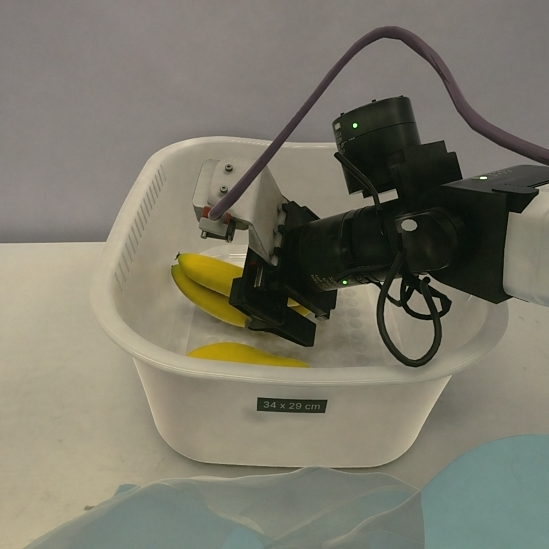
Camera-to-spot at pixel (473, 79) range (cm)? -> 56.3 cm
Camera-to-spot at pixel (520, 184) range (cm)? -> 24.4 cm
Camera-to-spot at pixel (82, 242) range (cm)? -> 63.3 cm
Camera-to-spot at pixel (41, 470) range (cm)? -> 38.4 cm
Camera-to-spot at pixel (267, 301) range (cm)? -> 38.0 cm
